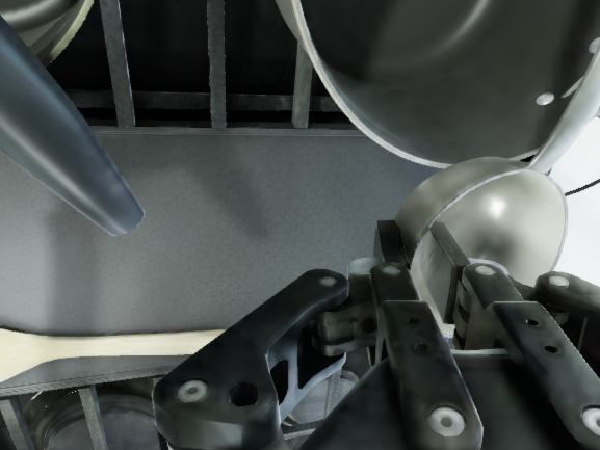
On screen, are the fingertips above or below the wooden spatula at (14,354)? Above.
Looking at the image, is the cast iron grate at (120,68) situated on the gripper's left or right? Left.
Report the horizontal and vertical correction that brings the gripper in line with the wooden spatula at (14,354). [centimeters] Left by 27.4cm / down by 15.5cm.
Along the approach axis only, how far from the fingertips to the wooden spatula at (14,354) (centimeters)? 12.9cm.
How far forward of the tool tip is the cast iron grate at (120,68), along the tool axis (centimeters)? 13.0cm.
